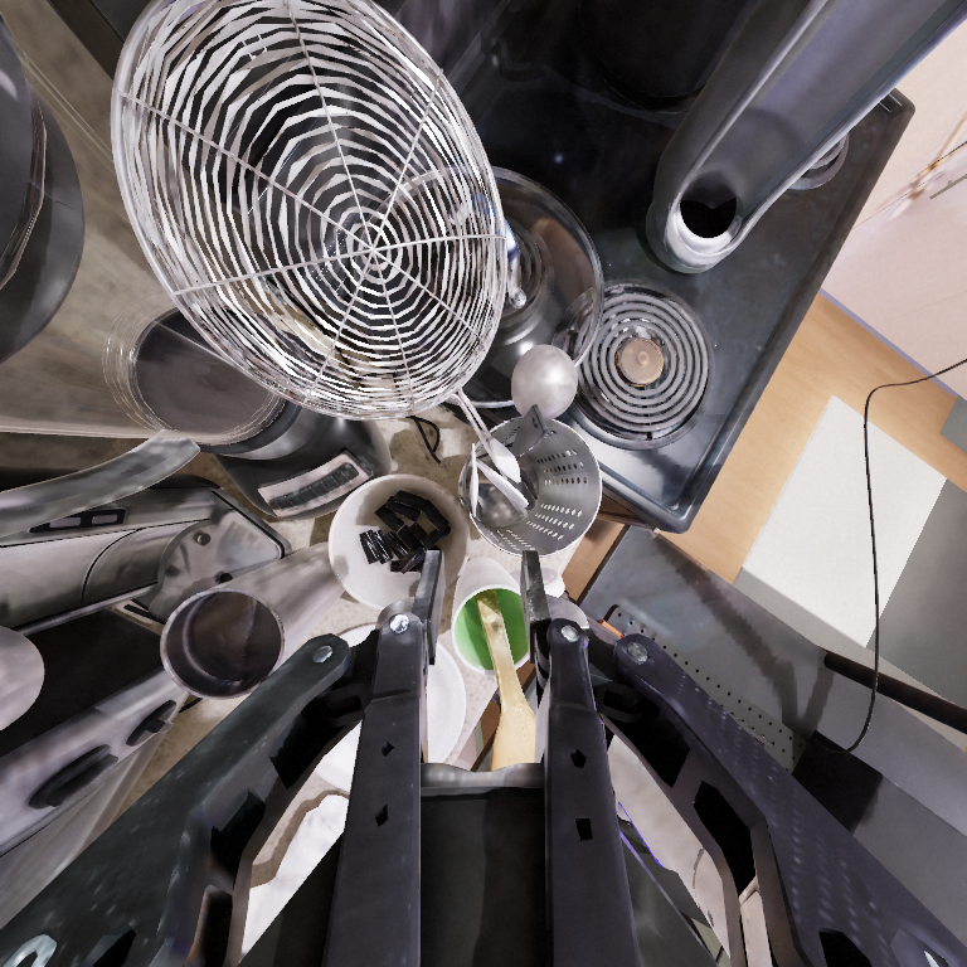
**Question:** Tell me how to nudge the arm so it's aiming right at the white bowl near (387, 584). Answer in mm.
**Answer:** left by 120 millimeters, down by 176 millimeters

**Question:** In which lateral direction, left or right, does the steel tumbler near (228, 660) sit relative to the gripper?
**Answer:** left

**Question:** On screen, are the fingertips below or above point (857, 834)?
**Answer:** above

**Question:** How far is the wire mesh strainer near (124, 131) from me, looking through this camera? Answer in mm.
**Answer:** roughly 96 millimeters

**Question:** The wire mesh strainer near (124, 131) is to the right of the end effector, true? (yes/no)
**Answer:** no

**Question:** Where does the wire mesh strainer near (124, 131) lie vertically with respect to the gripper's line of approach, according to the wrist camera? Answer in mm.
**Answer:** up by 153 millimeters

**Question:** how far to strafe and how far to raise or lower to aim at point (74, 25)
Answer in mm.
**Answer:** left by 223 millimeters, up by 251 millimeters

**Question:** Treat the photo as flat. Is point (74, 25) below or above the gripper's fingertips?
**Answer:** above

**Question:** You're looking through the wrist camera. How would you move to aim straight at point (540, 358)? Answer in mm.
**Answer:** right by 41 millimeters, up by 85 millimeters

